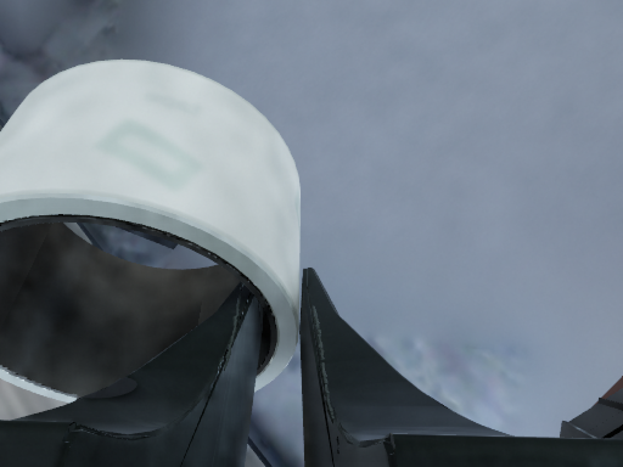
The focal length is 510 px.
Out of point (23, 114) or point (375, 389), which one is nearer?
point (375, 389)

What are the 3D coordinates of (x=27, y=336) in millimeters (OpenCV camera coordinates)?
(-82, 30, 147)

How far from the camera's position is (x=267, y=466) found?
3.836 ft

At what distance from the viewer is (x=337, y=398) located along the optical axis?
2.73 inches

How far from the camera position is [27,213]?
0.320 feet

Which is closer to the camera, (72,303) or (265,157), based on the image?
(265,157)

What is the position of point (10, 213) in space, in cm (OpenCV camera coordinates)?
(-5.7, -0.4, 9.7)

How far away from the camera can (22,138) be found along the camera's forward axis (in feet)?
0.37

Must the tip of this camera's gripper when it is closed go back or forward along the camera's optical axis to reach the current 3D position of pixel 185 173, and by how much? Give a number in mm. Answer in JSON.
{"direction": "back", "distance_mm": 33}

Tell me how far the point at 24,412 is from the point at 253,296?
38.32 inches

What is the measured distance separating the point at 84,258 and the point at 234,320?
98mm

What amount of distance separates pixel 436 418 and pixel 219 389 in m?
0.04

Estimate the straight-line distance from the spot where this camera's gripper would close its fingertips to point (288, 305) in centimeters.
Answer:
2.3

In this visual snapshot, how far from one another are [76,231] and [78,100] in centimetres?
147.9

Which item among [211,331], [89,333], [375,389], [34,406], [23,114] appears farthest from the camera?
[34,406]

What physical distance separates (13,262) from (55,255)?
1.8 centimetres

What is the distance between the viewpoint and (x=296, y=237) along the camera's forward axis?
0.14m

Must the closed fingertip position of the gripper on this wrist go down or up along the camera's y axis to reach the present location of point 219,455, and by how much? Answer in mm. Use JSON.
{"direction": "down", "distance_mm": 29}

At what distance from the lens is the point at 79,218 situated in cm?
9.8

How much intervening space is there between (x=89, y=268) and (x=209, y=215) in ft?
0.30

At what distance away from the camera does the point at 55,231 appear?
16.8cm

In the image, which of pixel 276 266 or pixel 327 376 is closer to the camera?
pixel 327 376

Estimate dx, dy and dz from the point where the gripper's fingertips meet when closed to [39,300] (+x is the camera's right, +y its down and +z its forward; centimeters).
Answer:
(-7.4, 1.2, 1.4)

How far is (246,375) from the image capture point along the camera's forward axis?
114 millimetres

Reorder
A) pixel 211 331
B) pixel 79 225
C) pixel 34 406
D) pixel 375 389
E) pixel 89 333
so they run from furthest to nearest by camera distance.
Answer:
pixel 79 225 > pixel 34 406 > pixel 89 333 > pixel 211 331 > pixel 375 389

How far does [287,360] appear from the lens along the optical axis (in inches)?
5.37

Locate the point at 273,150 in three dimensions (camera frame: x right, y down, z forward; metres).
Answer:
(-0.010, -0.023, 0.139)
